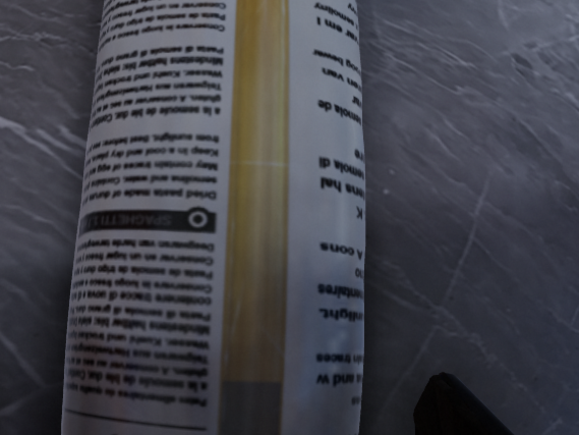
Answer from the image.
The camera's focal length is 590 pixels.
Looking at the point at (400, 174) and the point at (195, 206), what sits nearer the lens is the point at (195, 206).
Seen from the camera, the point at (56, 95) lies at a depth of 14.9 centimeters.
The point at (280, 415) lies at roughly 10.6 centimeters from the camera.
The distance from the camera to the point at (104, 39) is 12.7 centimeters.
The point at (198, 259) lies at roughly 10.9 centimeters from the camera.
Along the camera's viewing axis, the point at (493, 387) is 14.8 centimeters out.
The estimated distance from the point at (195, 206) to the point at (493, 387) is 9.4 centimeters.
